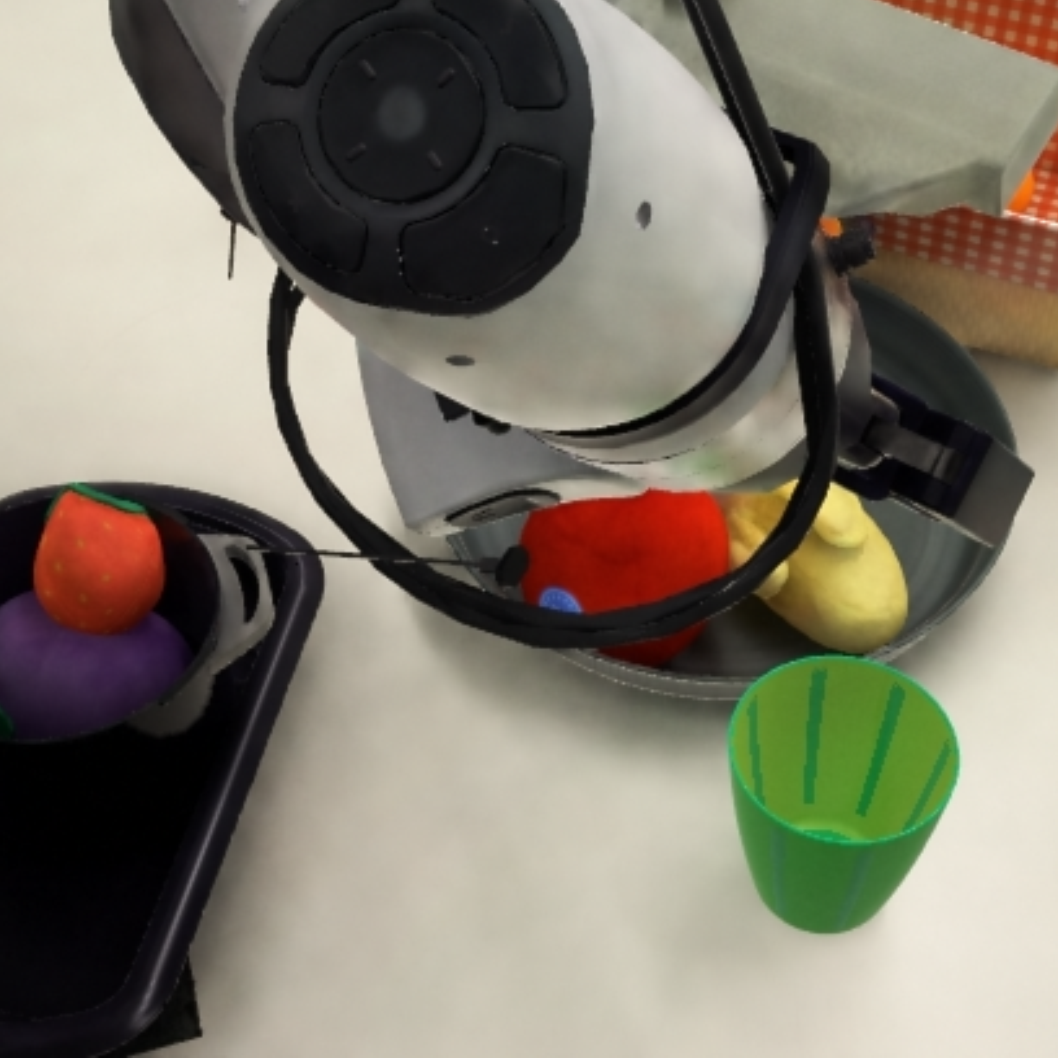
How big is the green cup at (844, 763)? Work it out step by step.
True size ≈ 9.8 cm
Edges: (844, 656), (844, 932)
Size in the image = 932 - 656 = 276 px
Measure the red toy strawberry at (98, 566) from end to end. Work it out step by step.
True size ≈ 5.0 cm
Edges: (77, 632), (121, 500)
Size in the image = √((121 - 77)² + (632 - 500)²) = 139 px
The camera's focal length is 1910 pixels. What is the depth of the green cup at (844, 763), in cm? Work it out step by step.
Distance = focal length × true size / size in the image = 1910 × 9.8 / 276 = 67.8 cm
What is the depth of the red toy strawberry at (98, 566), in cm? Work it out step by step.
Distance = focal length × true size / size in the image = 1910 × 5.0 / 139 = 68.7 cm
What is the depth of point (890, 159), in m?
0.486
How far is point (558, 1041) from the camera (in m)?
0.661
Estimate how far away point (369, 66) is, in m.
0.344
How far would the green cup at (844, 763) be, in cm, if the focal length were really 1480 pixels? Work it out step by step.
Distance = focal length × true size / size in the image = 1480 × 9.8 / 276 = 52.6 cm
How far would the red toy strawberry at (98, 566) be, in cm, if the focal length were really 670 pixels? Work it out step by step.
Distance = focal length × true size / size in the image = 670 × 5.0 / 139 = 24.1 cm
